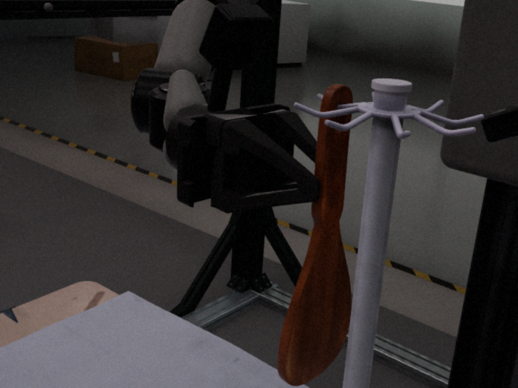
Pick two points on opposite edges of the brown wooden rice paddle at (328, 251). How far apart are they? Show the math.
Real size: about 18.6 cm
Edge pixels: (305, 383), (349, 137)
Size in pixels = sqrt((349 - 305)^2 + (383 - 137)^2) = 250 px
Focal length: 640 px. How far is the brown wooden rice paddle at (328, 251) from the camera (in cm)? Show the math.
Distance = focal length * real size / size in pixels = 640 * 18.6 / 250 = 47.6 cm
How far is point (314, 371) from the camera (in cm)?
48.0
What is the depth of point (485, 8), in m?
0.798
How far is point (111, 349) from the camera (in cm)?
82.8
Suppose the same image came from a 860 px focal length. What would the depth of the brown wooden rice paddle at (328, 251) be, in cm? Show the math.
Distance = focal length * real size / size in pixels = 860 * 18.6 / 250 = 64.0 cm
